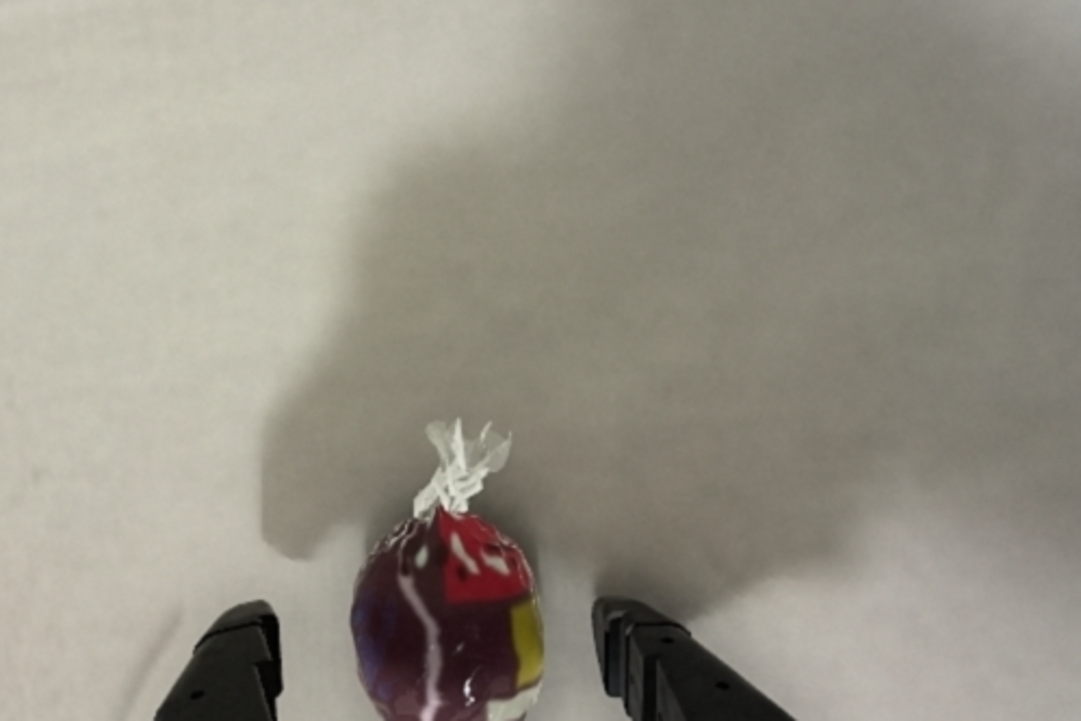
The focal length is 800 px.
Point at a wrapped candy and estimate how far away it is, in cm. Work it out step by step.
Pixel: (482, 652)
Edge pixels: (357, 573), (532, 573)
Size in the image = 532 - 357 = 175 px
Actual size ≈ 2.4 cm
Depth = focal length × actual size / size in the image = 800 × 2.4 / 175 = 11.0 cm
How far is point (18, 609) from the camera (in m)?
0.140
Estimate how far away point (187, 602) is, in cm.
13.2
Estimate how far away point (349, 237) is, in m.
0.129
